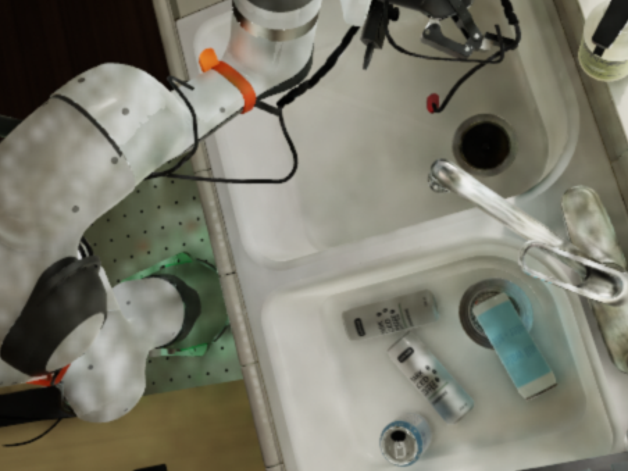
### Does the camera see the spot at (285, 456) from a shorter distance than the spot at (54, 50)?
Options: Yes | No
Yes

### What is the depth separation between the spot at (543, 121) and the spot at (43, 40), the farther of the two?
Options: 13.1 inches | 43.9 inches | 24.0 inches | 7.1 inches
43.9 inches

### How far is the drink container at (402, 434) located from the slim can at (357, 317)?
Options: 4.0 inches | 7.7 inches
7.7 inches

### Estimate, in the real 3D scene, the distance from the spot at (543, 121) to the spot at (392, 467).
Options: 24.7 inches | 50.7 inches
24.7 inches

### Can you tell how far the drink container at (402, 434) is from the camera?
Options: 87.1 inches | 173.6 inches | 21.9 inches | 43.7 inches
43.7 inches

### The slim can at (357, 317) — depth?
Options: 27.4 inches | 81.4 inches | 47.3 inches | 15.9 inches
47.3 inches

